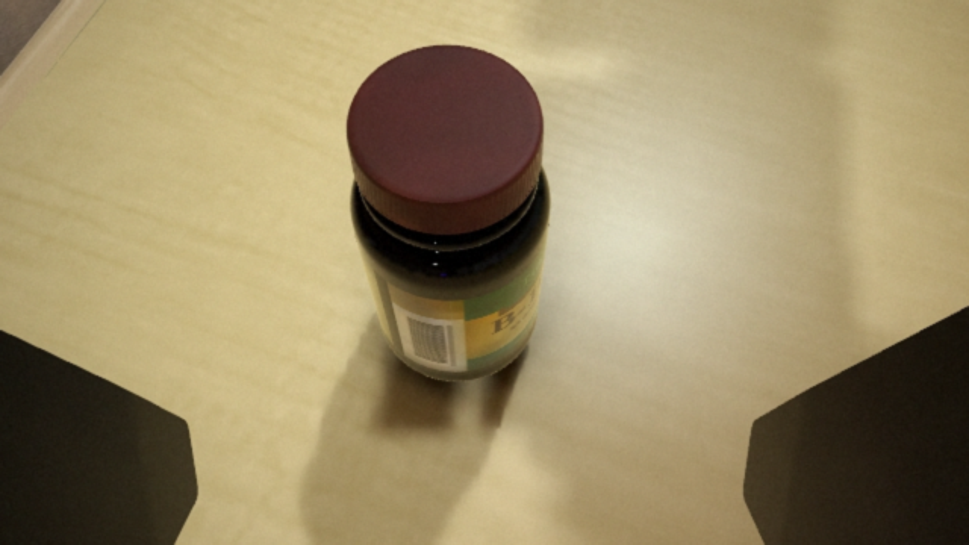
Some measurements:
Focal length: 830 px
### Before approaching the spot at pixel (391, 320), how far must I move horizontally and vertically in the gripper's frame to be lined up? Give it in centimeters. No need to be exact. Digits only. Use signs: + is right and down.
(-2, 3)

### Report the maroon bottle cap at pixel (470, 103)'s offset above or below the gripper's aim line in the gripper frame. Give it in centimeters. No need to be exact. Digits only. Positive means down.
-3

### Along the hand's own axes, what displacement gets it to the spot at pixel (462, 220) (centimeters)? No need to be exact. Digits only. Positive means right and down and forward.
(0, -1, 7)

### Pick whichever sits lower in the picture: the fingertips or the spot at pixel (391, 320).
The fingertips.

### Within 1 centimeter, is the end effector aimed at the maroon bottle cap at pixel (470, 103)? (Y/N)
N.

